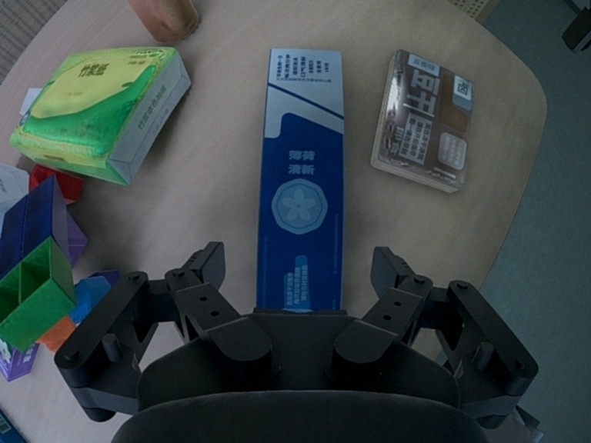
Input: what is distance of the point at (115,256) to the camera
Roughly is fine.
Output: 8 in or so.
Input: I want to know how far the brown package near (433,155) is from the camera. Roughly is fine.
Output: 8 in, roughly.
Input: Compute the depth of the point at (197,151) in camera coordinates. Roughly is fine.
Output: Approximately 9 in.
Input: Checking: how far is the point at (27,137) from my camera right now? Roughly is fine.
Output: Around 6 in.
Input: Need depth of the point at (355,101) from the camera. Roughly is fine.
Output: Estimated at 9 in.
